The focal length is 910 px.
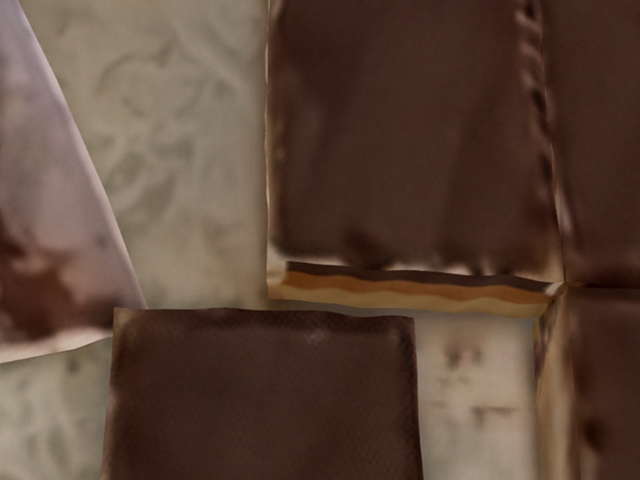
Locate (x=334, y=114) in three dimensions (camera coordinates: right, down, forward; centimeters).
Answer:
(0.3, -2.5, 17.9)

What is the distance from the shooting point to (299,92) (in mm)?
181

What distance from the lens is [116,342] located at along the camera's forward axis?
160 millimetres

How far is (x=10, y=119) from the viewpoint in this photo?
20.0cm

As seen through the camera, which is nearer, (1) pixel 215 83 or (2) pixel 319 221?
(2) pixel 319 221

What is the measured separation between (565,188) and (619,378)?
3.7cm

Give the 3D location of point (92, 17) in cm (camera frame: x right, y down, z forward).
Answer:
(-5.4, -5.3, 21.3)

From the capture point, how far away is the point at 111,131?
0.202 m

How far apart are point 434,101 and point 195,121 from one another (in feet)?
0.183

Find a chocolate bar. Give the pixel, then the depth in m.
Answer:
[393,42], 0.186 m

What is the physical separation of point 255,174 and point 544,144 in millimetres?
62

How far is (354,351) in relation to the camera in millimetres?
161

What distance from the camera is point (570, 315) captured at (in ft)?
0.545

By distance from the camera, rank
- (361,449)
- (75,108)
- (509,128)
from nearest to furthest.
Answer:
(361,449), (509,128), (75,108)

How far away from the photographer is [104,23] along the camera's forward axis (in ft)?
0.697

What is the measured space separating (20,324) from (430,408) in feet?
0.278

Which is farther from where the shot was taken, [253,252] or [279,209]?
[253,252]

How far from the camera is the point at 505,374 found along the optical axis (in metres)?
0.186
